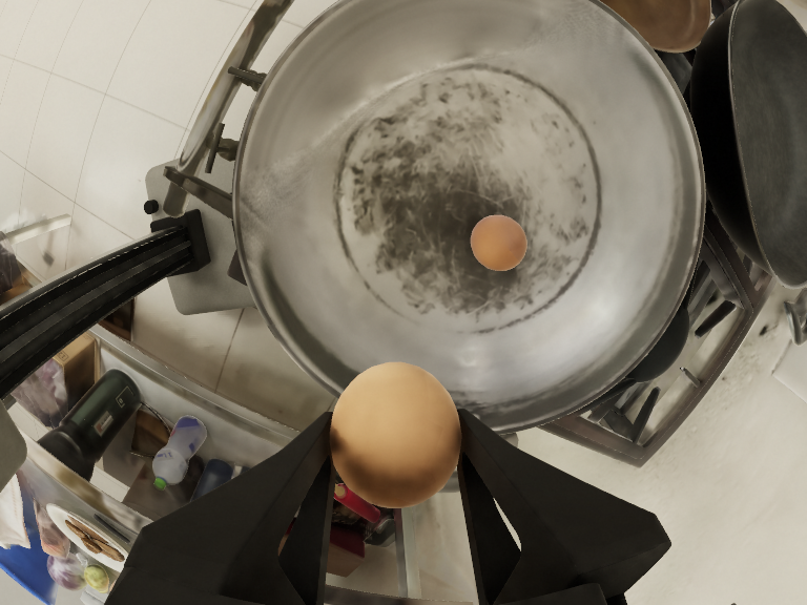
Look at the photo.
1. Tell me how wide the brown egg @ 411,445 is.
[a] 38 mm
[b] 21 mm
a
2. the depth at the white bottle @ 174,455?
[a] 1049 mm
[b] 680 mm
b
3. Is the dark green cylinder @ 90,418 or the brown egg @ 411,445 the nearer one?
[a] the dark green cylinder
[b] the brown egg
b
